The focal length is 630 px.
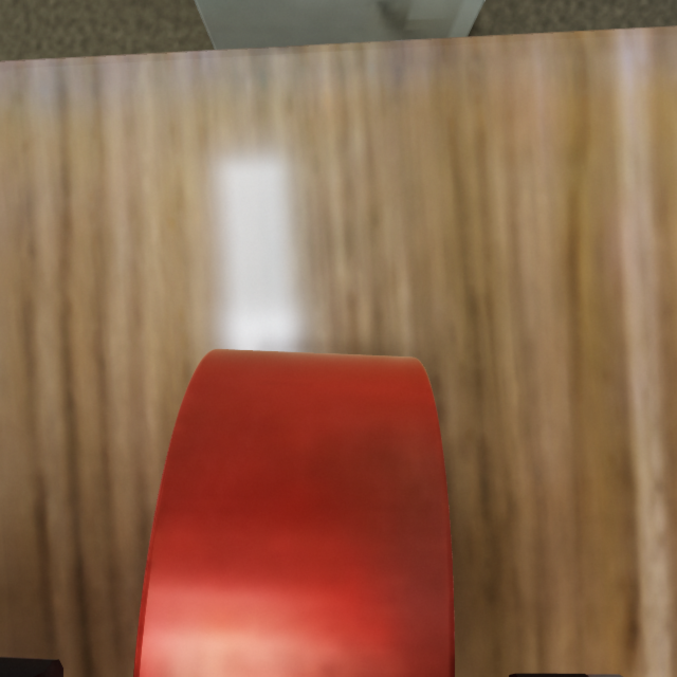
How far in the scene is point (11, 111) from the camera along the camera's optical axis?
0.166 m

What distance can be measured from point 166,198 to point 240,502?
0.347 ft

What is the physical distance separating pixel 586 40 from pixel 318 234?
0.088 meters

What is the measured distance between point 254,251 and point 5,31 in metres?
1.101

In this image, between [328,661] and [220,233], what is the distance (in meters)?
0.116

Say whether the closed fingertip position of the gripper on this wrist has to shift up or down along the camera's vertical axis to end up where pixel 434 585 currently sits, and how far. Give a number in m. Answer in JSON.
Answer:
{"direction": "up", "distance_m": 0.019}

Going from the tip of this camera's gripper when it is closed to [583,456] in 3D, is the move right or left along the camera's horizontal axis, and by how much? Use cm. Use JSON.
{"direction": "right", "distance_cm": 7.3}

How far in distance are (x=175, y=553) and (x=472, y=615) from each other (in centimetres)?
11.6

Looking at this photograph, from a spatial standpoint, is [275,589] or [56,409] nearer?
[275,589]

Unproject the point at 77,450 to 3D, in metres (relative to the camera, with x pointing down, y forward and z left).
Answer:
(0.030, 0.168, 0.069)

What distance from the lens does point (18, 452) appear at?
0.168 metres

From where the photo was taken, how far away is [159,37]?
3.361ft

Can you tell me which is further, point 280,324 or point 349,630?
point 280,324

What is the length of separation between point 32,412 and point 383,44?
0.441ft

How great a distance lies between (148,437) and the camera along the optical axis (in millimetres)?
168

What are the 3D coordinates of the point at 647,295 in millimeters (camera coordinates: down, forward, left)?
(-11, 170, -83)

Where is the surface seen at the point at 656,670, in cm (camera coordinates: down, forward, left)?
(9.0, 17.2, -8.6)

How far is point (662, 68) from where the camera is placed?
168 millimetres

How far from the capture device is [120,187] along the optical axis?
167 mm

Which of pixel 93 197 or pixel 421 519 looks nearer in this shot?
pixel 421 519

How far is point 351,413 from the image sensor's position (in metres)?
0.097

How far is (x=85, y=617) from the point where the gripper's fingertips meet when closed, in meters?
0.105

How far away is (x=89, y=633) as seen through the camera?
16.9 centimetres

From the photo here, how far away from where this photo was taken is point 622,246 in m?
0.169

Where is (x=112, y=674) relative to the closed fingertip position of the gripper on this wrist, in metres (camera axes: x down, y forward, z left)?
(0.039, 0.083, 0.053)
